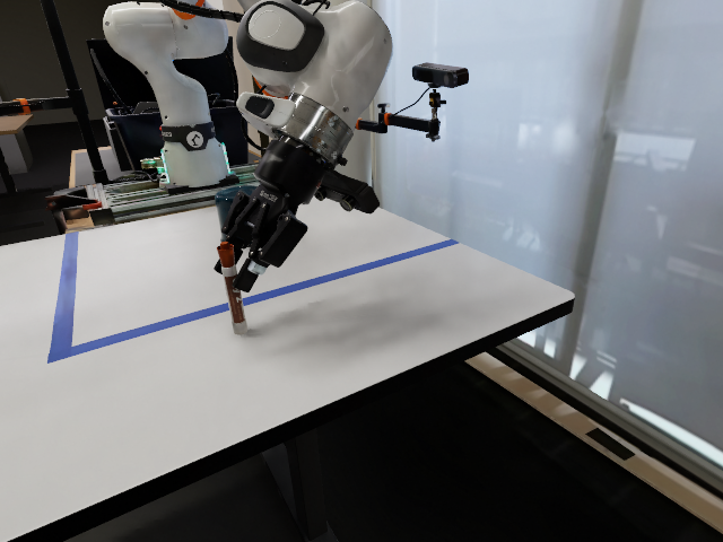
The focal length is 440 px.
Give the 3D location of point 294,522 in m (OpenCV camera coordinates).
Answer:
(-0.169, 0.633, 1.095)

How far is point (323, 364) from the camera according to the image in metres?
0.485

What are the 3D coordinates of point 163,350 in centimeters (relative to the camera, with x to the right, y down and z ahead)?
(-23.7, 9.6, 52.0)

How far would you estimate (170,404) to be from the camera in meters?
0.435

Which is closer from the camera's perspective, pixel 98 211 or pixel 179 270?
pixel 179 270

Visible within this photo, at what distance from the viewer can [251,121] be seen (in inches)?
20.61

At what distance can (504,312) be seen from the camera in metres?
0.569

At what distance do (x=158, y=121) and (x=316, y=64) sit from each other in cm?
83.9

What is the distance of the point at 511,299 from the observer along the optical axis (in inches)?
23.51

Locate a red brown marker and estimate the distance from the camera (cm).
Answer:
(234, 302), 52.3 cm

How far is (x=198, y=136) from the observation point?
1008 mm

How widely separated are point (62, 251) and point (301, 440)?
59.7cm

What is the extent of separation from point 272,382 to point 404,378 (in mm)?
142

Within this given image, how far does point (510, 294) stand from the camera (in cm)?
61.1

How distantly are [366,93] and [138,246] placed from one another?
1.863ft

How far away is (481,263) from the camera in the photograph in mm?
705

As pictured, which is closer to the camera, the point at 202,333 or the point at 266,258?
the point at 266,258

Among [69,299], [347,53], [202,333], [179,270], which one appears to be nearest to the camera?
[347,53]
